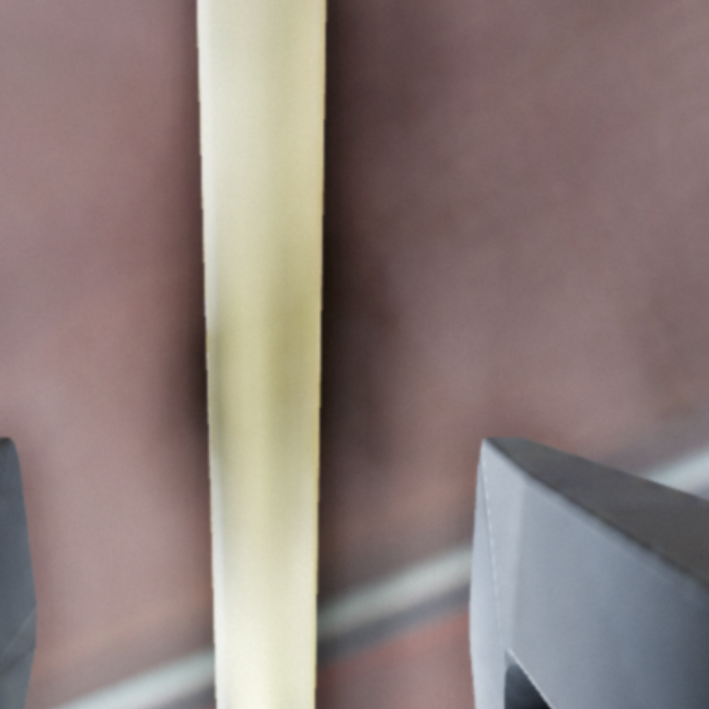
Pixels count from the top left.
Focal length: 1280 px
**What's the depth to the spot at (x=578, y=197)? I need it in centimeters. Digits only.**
7.8

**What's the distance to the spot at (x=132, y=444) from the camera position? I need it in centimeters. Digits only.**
8.4

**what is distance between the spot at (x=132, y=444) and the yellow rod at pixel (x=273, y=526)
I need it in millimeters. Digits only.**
11

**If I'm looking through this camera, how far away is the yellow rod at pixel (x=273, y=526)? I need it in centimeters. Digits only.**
8.1

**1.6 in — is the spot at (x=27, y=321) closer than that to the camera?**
no

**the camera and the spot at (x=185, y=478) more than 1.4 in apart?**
yes

